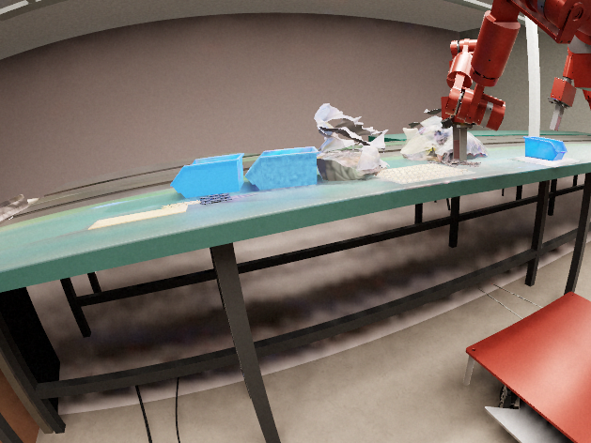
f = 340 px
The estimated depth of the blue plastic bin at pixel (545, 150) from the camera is 90 centimeters.
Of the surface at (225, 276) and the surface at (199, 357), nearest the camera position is the surface at (225, 276).
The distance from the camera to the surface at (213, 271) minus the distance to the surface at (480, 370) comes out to 57 centimeters.
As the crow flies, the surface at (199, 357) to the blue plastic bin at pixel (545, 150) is 131 centimeters.
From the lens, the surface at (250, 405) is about 103 centimeters away.
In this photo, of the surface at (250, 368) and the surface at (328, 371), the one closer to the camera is the surface at (250, 368).
